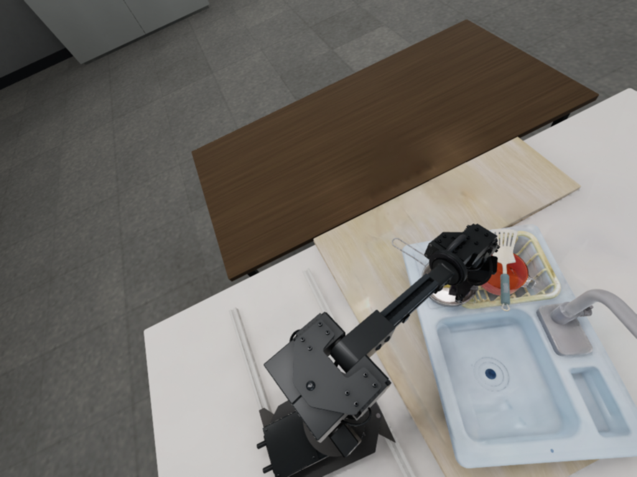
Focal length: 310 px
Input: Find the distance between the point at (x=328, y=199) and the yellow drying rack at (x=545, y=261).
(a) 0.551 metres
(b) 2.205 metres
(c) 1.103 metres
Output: a
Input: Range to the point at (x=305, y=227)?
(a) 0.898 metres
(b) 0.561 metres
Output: a
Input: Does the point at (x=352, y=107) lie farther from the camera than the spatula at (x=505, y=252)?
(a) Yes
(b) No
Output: a
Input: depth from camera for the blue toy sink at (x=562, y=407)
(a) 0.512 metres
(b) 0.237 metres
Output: a
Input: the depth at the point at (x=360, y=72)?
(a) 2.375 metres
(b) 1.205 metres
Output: b
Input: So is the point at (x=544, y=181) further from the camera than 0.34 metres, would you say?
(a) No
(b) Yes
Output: b
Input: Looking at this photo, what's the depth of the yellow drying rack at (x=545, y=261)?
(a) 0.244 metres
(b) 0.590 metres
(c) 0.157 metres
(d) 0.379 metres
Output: b
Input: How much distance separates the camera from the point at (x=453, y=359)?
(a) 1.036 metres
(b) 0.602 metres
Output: b
